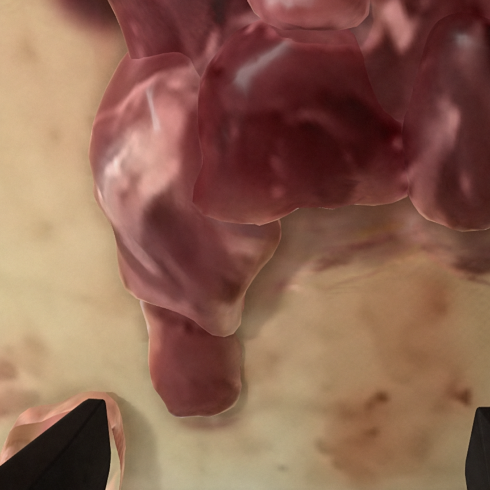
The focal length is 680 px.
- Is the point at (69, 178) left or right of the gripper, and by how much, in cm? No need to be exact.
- left 6 cm
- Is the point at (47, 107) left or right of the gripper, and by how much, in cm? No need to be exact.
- left 7 cm
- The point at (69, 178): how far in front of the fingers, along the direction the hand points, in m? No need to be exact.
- 0.09 m
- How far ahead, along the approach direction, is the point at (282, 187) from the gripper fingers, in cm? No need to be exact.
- 5 cm
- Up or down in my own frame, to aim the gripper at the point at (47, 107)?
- up
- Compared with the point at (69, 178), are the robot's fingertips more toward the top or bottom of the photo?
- bottom
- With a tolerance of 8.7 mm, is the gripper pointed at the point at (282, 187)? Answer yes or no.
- no
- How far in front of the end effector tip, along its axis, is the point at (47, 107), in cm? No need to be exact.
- 9 cm
